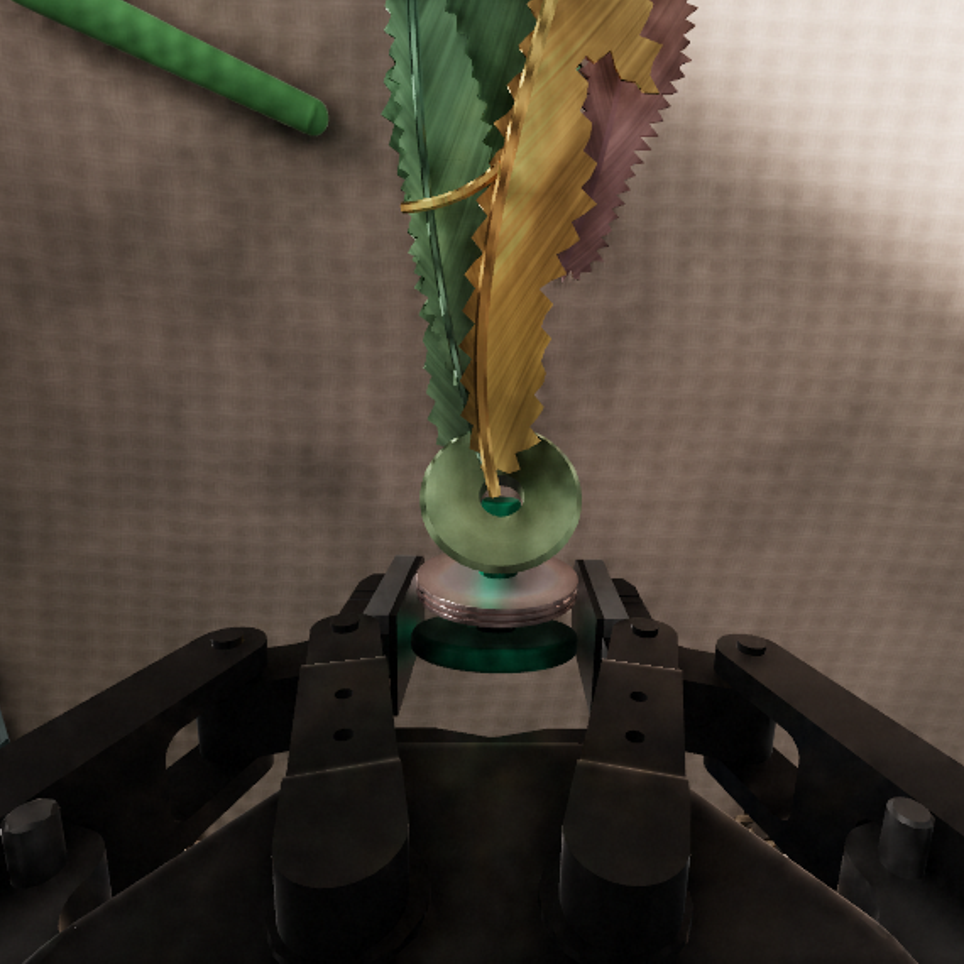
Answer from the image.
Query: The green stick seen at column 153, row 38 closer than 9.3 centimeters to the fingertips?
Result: no
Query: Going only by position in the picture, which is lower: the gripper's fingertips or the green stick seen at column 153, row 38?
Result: the gripper's fingertips
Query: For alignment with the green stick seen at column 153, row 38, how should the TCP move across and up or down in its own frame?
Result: left by 9.7 centimeters, up by 14.7 centimeters
